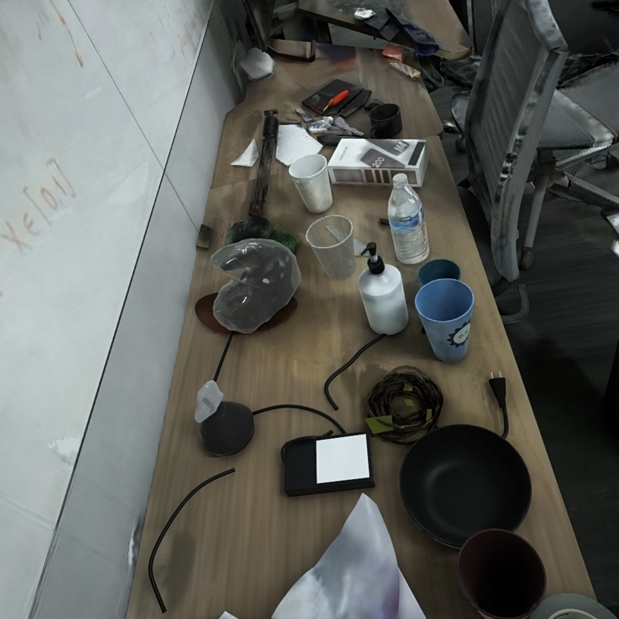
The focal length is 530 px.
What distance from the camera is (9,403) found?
2.112 ft

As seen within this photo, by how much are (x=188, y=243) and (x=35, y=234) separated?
1.752 ft

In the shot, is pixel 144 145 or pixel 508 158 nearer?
pixel 508 158

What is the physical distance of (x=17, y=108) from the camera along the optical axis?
753mm

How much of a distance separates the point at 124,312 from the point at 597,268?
1579mm

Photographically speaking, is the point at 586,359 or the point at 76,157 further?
the point at 586,359

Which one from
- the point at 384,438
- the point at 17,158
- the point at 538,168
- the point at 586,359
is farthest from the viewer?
the point at 538,168

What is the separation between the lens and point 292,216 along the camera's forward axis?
1286 mm

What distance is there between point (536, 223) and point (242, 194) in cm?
107.0

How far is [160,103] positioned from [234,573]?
1.019 meters

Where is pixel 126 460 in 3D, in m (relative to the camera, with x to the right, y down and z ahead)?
(-0.295, 0.243, 0.863)

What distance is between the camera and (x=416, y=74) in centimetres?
154.1

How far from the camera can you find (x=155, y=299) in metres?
1.054

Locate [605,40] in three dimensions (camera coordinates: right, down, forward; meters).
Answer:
(0.975, -0.887, 1.752)

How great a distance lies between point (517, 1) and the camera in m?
1.010

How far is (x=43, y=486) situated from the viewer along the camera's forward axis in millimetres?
674

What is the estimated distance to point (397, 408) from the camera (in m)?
0.880
